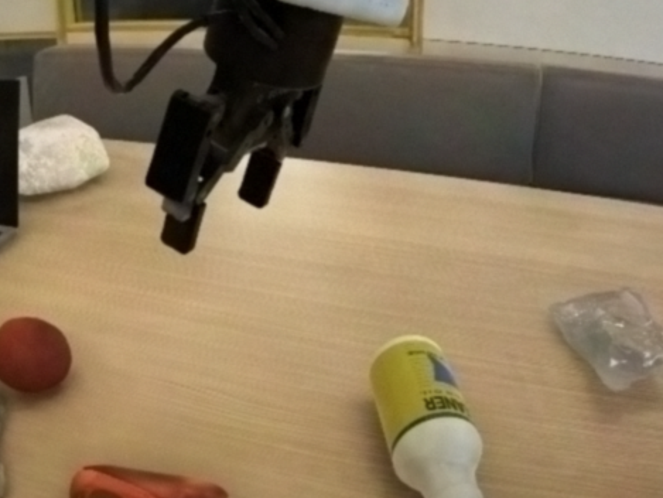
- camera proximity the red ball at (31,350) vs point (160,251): the red ball at (31,350)
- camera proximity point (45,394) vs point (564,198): point (45,394)
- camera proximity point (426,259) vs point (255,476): point (255,476)
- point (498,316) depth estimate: 76 cm
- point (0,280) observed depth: 80 cm
